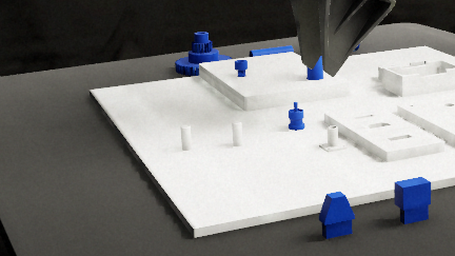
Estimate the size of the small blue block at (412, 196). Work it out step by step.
Actual size ~ 2.8 cm
Edges: (412, 178), (412, 222)
Apparent size = 222 - 178 = 44 px
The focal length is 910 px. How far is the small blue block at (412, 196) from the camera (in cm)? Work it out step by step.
Distance = focal length * actual size / apparent size = 910 * 2.8 / 44 = 57.9 cm
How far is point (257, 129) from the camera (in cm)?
76.6
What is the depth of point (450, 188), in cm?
63.9
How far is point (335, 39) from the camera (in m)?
0.744
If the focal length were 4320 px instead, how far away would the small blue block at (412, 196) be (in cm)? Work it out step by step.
Distance = focal length * actual size / apparent size = 4320 * 2.8 / 44 = 274.9 cm
